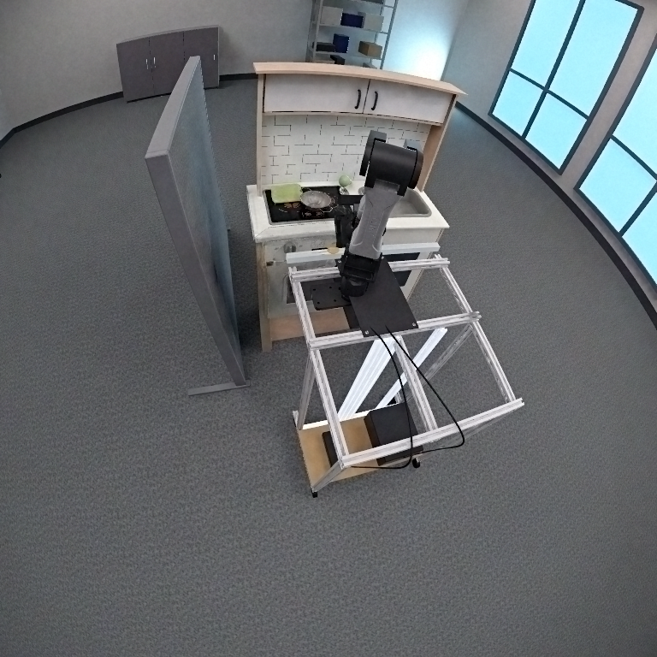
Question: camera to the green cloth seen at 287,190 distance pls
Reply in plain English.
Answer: Measured from the camera, the green cloth seen at 287,190 is 99.6 cm away.

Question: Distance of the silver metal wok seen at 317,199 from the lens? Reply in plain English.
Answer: The silver metal wok seen at 317,199 is at a depth of 98.2 cm.

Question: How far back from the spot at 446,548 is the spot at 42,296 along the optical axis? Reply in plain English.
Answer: Subtracting the depth of the spot at 446,548 from that of the spot at 42,296 gives 35.3 cm.

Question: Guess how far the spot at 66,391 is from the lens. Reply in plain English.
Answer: The depth of the spot at 66,391 is 117.3 cm.

